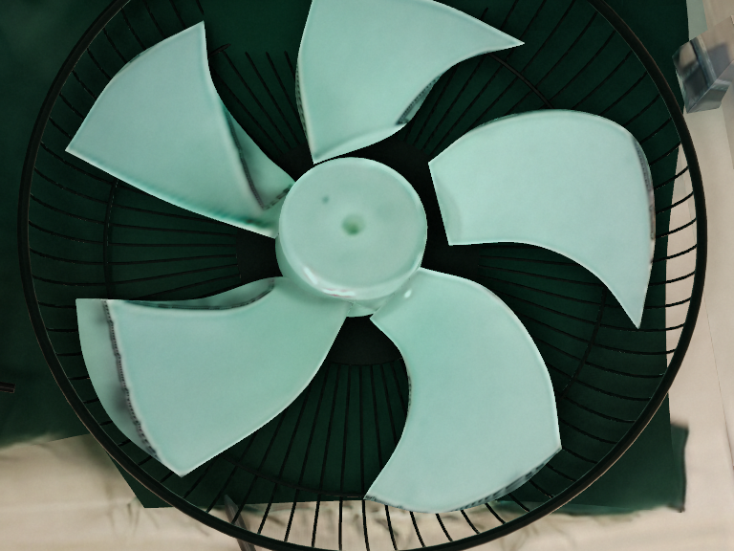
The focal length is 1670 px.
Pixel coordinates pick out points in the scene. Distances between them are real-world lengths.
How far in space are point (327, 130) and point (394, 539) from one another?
0.180 metres

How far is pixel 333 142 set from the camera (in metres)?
0.732

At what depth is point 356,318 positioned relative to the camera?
0.742 m

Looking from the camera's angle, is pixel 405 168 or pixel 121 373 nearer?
pixel 121 373

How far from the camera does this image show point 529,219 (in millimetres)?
742

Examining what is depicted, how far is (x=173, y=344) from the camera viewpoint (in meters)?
0.711

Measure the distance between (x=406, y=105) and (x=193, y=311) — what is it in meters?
0.135

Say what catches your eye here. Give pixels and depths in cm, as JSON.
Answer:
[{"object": "black fan guard", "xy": [291, 160], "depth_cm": 76.1}, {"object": "mint green fan blade", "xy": [152, 364], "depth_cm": 70.3}, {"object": "silver partition clamp", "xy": [716, 69], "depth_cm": 75.7}]

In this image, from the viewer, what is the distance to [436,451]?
0.707 m

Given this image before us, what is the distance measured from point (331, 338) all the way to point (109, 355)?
0.094 meters

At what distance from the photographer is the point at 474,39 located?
76.8 cm

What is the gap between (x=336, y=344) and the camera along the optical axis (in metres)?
0.738

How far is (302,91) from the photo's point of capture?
731 millimetres

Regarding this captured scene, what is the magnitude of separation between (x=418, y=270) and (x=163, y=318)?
112mm

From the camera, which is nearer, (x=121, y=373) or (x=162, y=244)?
(x=121, y=373)

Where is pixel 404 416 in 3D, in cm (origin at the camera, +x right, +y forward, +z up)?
(1.7, 73.2, -6.2)

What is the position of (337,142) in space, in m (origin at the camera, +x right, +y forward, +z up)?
(-0.013, 0.733, 0.059)
